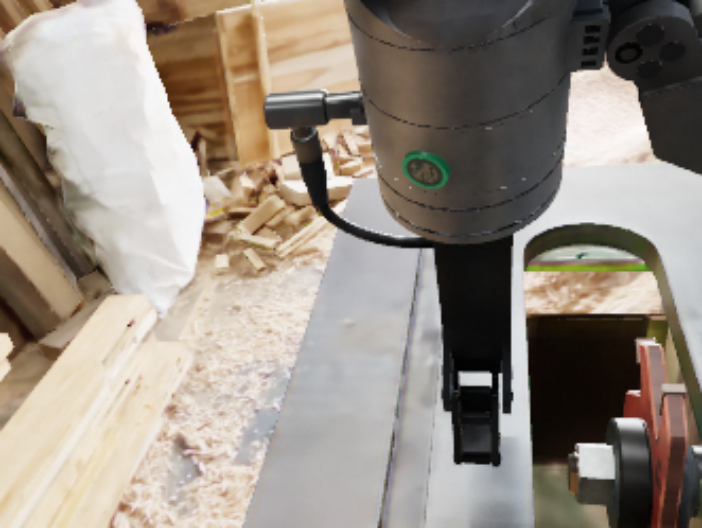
Q: Can you tell me whether the black spacer ring at (630,514) or the point at (471,109) is closer to the camera?
A: point at (471,109)
Q: how far away is the black spacer ring at (630,514) from the point at (471,109)
Answer in inches. Roughly is fine.
A: 12
Q: Could you estimate how far the point at (404,437) is from the camera? Answer in inches. Roughly is fine.
A: 17
Q: Quick one: depth of the point at (482,107)? Answer in inches. Roughly is fine.
A: 8
Q: Which is at a greater distance from the camera, the point at (546,183) or the point at (162,380)?
A: point at (162,380)
Q: Now find how far the point at (404,437) is from the point at (546,183). Answer in inches. Roughly is fine.
A: 10
Q: Which is nearer to us in this shot, the point at (115,189) or the point at (420,244)?
A: point at (420,244)
Q: Please determine how far apart the point at (420,244) and the point at (115,189) are. Answer in inches. Roughly is fine.
A: 81
